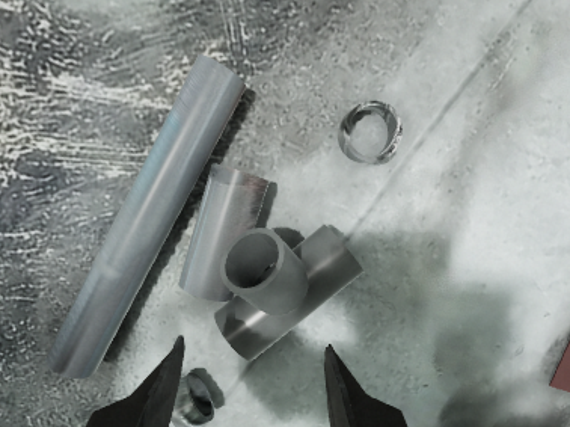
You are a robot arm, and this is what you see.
Would you mind estimating how wide the grey pipe tee fitting at x=306, y=284 is in millimetres? Tell me briefly.

It measures about 62 millimetres.

Would you mind estimating how wide the long grey pipe at x=121, y=257 is in millimetres? Tell me briefly.

I'd say 21 millimetres.

Need depth of the grey pipe tee fitting at x=306, y=284 from the camera. (Unit: millimetres) Tell me briefly.

The camera is 148 millimetres from the grey pipe tee fitting at x=306, y=284.

